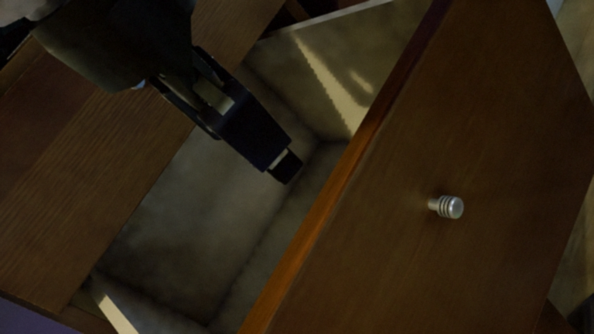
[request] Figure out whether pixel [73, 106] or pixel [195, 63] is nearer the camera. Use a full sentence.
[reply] Of pixel [195, 63] and pixel [73, 106], the shallower in depth is pixel [195, 63].
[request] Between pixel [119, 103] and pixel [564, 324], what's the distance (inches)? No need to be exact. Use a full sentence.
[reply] Measured point to point, pixel [119, 103] and pixel [564, 324] are 35 inches apart.
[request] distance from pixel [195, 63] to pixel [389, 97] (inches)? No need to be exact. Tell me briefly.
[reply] From pixel [195, 63] to pixel [389, 97] it is 4 inches.
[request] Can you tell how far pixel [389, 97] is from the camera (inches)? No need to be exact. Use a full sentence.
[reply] The distance from the camera to pixel [389, 97] comes out to 9 inches.
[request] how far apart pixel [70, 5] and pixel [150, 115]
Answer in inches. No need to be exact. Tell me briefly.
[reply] The distance from pixel [70, 5] to pixel [150, 115] is 7 inches.
